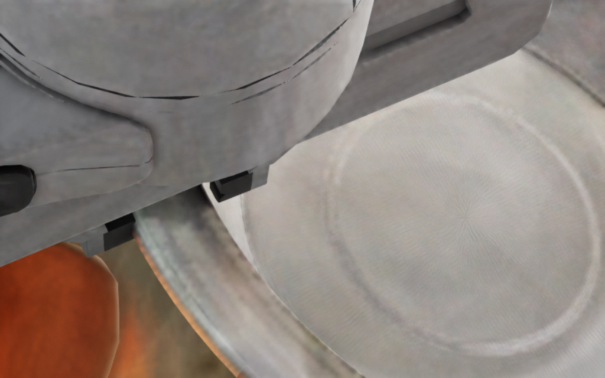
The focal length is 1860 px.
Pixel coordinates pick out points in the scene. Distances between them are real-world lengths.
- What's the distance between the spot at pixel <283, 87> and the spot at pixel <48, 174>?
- Best guess: 0.050 m.
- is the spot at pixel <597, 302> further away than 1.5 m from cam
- no
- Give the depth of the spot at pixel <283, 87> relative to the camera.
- It's roughly 0.357 m from the lens.
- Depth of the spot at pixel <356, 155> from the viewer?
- About 0.646 m from the camera.
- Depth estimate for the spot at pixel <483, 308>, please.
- It's 0.631 m away.
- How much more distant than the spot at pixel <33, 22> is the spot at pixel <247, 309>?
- The gap is 0.156 m.
